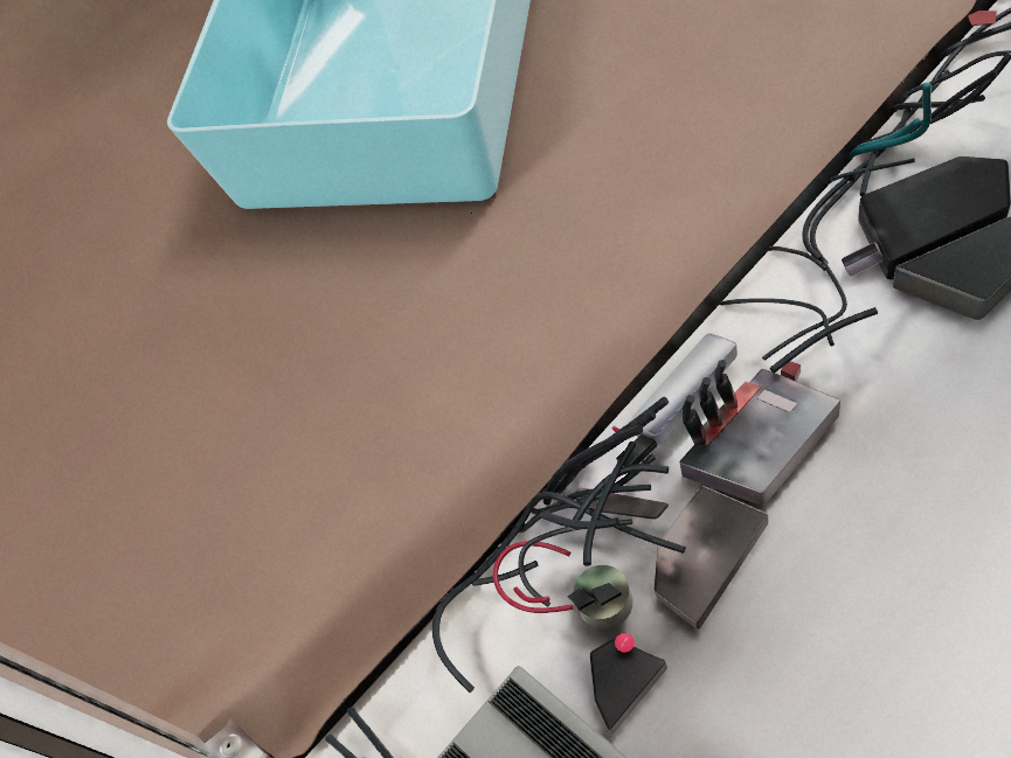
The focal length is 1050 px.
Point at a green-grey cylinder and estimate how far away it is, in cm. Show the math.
Position in the image: (603, 607)
Edges: (584, 571), (622, 623)
Span in the image = √((622 − 584)² + (623 − 571)²) = 64 px
Actual span ≈ 4.0 cm
Depth = focal length × actual span ÷ span in the image = 1050 × 4.0 ÷ 64 = 65.6 cm
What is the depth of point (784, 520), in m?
0.673
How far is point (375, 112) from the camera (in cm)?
90.1
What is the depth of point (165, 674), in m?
0.677
